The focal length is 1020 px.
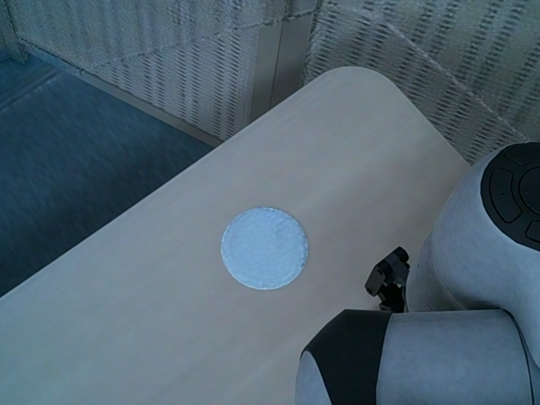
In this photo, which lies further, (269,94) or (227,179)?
(269,94)

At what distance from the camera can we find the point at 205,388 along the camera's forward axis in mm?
847

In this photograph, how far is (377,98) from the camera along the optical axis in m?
0.959

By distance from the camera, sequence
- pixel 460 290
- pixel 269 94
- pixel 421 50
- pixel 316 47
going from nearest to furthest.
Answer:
pixel 460 290 < pixel 421 50 < pixel 316 47 < pixel 269 94

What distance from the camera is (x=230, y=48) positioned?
1.400m

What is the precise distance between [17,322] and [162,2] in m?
0.647

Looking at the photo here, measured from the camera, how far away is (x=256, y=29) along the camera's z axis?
52.15 inches

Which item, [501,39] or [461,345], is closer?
[461,345]

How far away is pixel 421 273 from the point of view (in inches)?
24.87

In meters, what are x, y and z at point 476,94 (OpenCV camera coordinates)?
(0.248, -0.129, 1.226)

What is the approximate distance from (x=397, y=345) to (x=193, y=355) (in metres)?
0.364

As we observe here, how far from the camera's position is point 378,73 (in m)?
0.969

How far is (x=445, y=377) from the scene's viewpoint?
1.680 ft

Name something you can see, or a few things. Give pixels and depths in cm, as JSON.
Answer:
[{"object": "round disc", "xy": [273, 248], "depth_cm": 89.4}]

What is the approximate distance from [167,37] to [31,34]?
33.3cm

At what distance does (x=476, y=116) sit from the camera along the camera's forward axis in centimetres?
126.9

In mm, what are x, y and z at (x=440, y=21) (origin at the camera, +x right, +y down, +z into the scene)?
(188, -200, 1134)

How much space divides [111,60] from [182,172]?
0.745m
